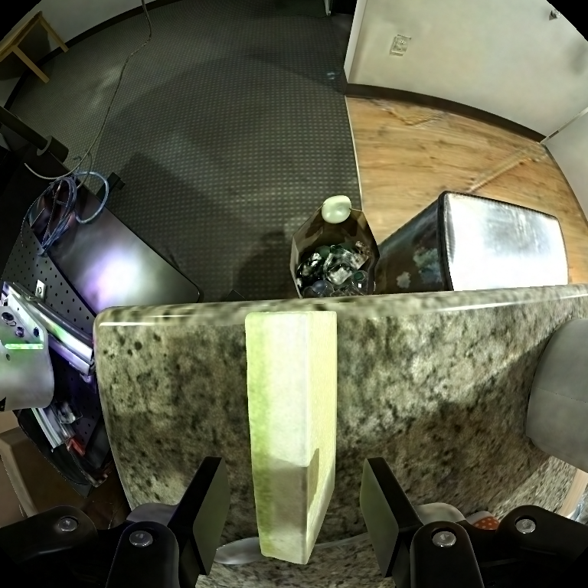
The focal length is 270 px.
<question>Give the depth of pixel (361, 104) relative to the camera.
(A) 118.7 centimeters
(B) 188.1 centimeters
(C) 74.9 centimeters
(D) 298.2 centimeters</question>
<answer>(A) 118.7 centimeters</answer>
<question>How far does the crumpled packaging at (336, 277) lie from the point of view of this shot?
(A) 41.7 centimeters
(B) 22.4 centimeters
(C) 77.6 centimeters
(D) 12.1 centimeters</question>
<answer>(C) 77.6 centimeters</answer>
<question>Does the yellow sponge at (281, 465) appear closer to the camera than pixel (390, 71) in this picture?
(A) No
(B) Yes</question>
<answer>(B) Yes</answer>
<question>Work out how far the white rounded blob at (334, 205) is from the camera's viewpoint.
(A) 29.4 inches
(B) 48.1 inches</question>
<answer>(A) 29.4 inches</answer>
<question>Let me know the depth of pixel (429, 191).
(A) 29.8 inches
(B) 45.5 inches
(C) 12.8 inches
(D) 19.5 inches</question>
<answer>(B) 45.5 inches</answer>
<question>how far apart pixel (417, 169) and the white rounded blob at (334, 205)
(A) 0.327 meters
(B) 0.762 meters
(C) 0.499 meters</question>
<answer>(B) 0.762 meters</answer>
